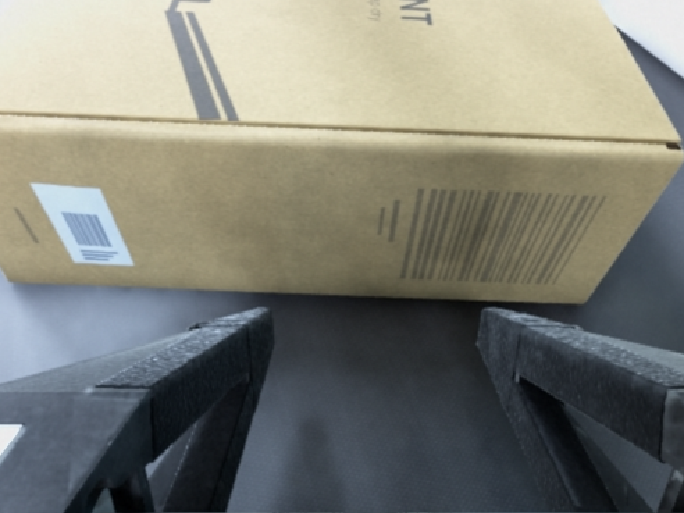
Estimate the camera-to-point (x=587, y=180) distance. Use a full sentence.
The z-distance from the camera to point (x=587, y=180) is 14.2cm.
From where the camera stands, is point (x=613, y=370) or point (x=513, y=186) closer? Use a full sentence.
In this photo, of point (x=613, y=370) and point (x=513, y=186), the one closer to the camera is point (x=613, y=370).
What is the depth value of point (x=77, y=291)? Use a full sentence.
Point (x=77, y=291) sits 18.6cm from the camera.
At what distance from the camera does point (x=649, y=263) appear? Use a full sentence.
Looking through the camera, point (x=649, y=263) is about 20.3cm away.
